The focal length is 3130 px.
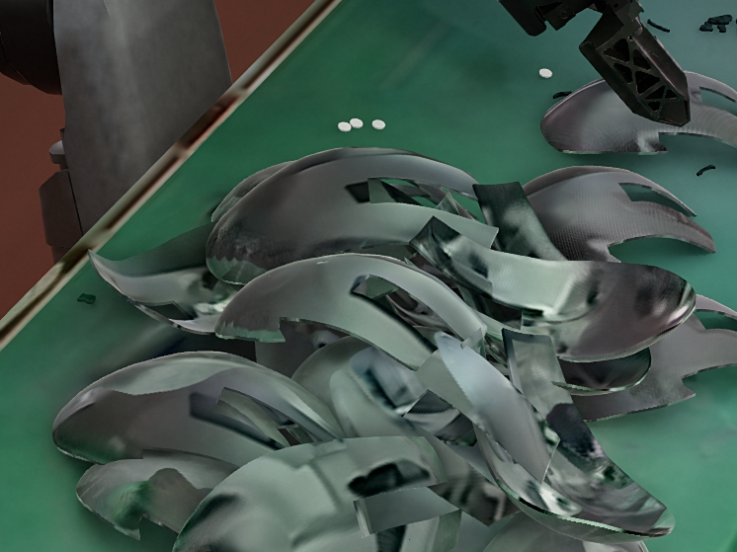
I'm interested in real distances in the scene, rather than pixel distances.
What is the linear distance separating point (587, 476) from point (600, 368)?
6.0cm

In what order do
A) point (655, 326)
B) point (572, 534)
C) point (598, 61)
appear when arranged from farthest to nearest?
point (598, 61)
point (655, 326)
point (572, 534)

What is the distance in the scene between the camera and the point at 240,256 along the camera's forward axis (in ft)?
4.302

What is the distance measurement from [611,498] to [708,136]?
0.873 feet

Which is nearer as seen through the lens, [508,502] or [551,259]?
[508,502]

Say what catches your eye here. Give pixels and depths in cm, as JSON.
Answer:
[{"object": "grey mouse shell", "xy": [590, 118], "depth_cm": 144.3}]

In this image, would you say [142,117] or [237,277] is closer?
[237,277]

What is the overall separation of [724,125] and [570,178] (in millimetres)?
97

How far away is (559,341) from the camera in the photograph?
1.281 metres

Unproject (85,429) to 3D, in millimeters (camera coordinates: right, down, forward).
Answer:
(-111, 60, 1223)

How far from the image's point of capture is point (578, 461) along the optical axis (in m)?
1.247

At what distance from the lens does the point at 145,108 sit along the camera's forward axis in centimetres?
161.1

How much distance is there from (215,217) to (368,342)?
149 mm

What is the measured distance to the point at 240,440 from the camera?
120.3 cm

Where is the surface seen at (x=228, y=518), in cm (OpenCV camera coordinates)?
(-5.2, 9.1, 116.6)

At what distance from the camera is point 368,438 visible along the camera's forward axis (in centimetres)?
118.6

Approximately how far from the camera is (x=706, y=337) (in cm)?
131.9

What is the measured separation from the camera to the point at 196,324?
4.250 ft
